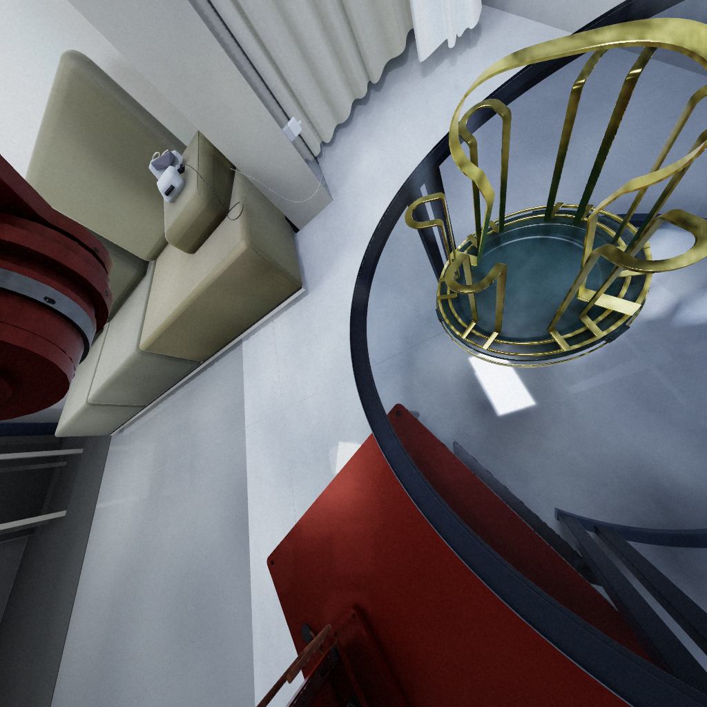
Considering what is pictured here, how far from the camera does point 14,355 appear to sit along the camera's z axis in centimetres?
9.1

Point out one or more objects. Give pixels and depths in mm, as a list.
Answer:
- gold cup rack (489, 305): 279 mm
- white electronic gadget (159, 165): 971 mm

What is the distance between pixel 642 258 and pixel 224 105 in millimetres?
1383

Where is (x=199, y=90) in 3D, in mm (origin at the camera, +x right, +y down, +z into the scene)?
(-590, -1005, 825)

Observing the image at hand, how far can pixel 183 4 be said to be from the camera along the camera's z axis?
2.220 feet

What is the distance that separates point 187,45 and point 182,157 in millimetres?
377

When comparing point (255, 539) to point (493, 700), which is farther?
point (255, 539)

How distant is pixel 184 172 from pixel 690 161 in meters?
1.52

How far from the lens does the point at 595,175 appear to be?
0.601 feet

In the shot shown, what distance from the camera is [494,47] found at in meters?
0.94

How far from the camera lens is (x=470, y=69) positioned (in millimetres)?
983

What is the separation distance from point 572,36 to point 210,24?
135.1cm

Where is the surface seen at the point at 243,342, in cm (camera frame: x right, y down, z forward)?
(-72.0, -7.0, 140.9)

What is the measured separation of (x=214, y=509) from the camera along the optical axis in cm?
114.1

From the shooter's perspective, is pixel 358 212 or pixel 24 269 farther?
pixel 358 212

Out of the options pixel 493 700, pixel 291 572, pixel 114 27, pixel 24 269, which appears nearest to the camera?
pixel 24 269

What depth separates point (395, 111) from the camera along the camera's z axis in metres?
1.19

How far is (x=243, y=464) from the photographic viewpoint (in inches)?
43.74
